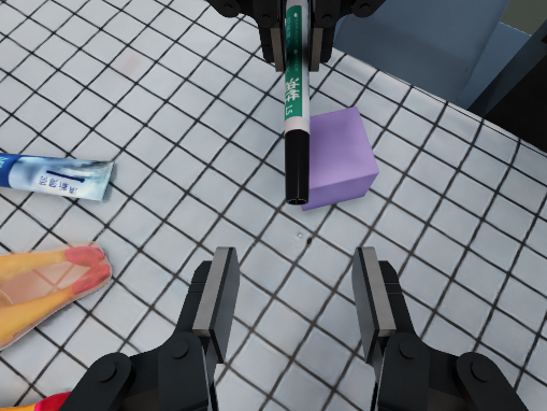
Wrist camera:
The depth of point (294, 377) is 30.6 cm.
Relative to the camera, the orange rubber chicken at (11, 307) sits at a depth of 29.4 cm.
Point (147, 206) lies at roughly 36.6 cm from the camera.
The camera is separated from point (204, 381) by 8.8 cm.
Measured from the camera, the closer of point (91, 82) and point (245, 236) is point (245, 236).
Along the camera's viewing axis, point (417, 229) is 33.5 cm out.
